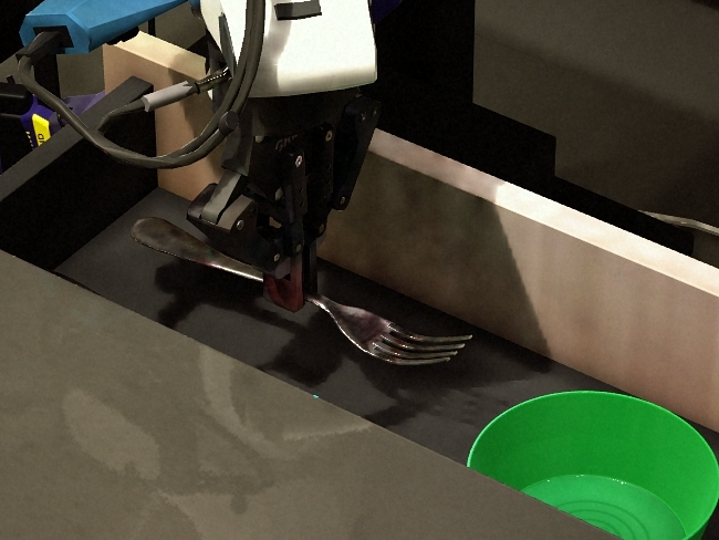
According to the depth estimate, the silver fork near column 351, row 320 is 5.0 feet from the camera.
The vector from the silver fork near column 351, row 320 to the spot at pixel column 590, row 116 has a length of 5.2 feet.
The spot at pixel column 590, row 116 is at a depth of 10.1 feet.
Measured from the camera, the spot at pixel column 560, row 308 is 5.0 feet away.
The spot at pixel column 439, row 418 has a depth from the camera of 5.0 feet.
